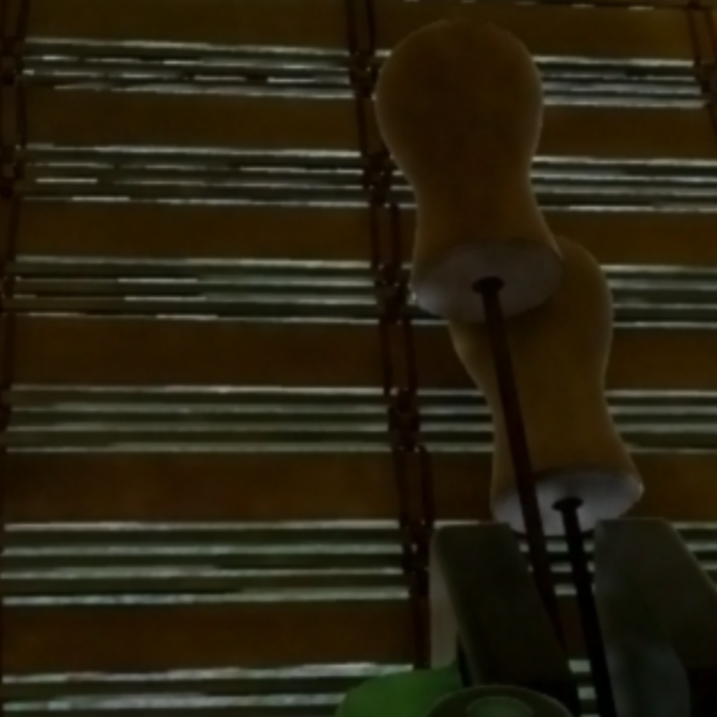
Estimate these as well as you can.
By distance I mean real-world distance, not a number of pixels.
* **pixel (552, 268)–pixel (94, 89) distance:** 8.3 cm.
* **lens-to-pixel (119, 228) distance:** 21.0 cm.
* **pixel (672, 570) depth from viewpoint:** 15.3 cm.
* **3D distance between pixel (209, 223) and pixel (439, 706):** 10.1 cm.
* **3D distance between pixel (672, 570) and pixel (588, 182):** 8.4 cm.
